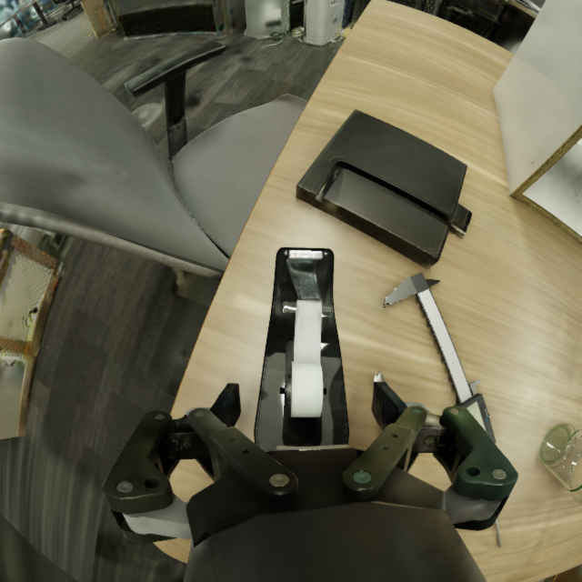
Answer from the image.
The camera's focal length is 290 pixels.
Operator: For this image, is the flat black box near (366, 154) less than 50 cm away from the camera?
[A] Yes [B] No
Robot: [A] Yes
Operator: Which one is more in the foreground, point (391, 403) or point (576, 280)?
[A] point (391, 403) [B] point (576, 280)
Robot: [A] point (391, 403)
Operator: Tell me the distance from the viewpoint to the black tape dispenser near (306, 346).
[A] 14.1 cm [B] 27.9 cm [C] 19.8 cm [D] 10.0 cm
Robot: [C] 19.8 cm
